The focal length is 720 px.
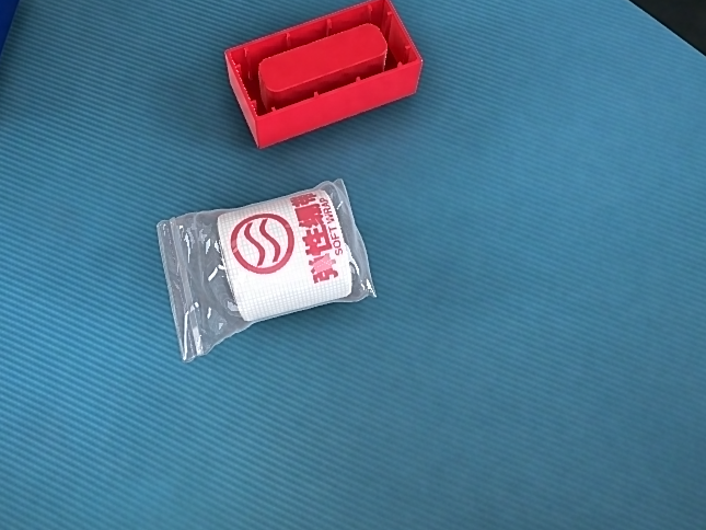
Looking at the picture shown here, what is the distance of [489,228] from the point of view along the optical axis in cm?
26.5

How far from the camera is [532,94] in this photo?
0.286 m

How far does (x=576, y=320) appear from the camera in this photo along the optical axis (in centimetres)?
25.4

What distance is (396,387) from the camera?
0.242 metres

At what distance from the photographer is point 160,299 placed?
0.249 m

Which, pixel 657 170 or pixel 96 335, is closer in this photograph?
pixel 96 335

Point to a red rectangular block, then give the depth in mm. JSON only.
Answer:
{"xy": [336, 84], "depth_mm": 267}

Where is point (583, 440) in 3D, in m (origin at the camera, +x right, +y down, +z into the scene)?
(0.074, 0.057, 0.239)

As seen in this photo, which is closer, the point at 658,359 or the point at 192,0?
the point at 658,359

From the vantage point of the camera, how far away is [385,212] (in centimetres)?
26.6

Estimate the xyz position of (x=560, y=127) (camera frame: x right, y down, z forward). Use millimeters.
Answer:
(77, -51, 281)

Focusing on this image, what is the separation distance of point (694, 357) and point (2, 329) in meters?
0.236

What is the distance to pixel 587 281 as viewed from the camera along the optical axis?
25.9 centimetres

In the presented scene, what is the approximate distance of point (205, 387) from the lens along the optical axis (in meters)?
0.239

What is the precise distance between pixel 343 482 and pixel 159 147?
0.141 meters

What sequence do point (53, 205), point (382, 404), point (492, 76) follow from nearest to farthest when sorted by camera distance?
point (382, 404), point (53, 205), point (492, 76)

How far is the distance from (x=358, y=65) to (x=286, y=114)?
0.105 ft

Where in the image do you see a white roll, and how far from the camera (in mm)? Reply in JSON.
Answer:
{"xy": [231, 287], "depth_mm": 215}

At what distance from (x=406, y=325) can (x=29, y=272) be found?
0.136 meters
